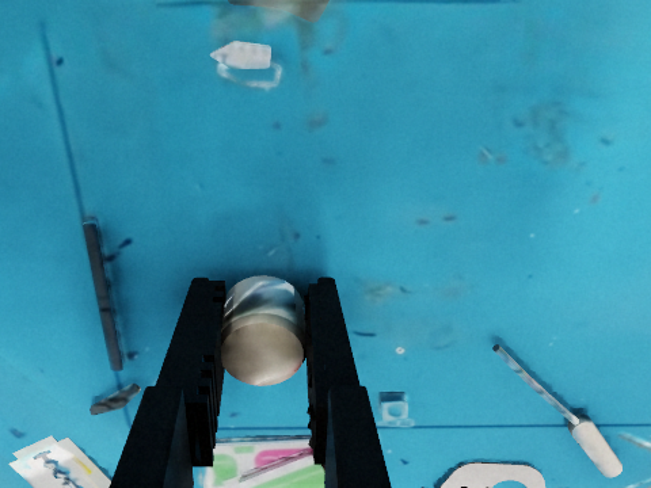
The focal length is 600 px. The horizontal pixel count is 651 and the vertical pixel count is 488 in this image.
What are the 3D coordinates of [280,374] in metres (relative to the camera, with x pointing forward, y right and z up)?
(0.126, -0.010, -0.027)

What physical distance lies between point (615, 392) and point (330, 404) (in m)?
0.105

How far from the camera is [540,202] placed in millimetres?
134

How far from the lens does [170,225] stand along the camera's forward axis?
0.132 metres

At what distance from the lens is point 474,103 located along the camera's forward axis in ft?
0.399

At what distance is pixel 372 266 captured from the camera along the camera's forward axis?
14.0cm

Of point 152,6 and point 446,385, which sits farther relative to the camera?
point 446,385

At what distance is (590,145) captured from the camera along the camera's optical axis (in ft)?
0.420

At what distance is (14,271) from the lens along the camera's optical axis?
135 mm

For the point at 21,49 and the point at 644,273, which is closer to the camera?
the point at 21,49

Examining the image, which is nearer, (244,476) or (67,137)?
(67,137)

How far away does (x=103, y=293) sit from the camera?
0.448 feet

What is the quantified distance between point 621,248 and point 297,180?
0.076 meters

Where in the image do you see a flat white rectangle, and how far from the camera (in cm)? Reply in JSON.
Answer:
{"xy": [35, 479], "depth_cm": 17.1}

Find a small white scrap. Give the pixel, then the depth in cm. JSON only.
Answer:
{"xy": [233, 57], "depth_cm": 11.1}

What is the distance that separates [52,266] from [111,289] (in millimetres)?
14

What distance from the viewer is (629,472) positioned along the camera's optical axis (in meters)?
0.184

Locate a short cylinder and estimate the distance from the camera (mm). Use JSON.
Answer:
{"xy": [270, 307], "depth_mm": 121}

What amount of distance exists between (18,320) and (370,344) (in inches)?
3.43

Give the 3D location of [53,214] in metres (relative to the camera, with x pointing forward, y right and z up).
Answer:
(0.128, -0.059, 0.006)
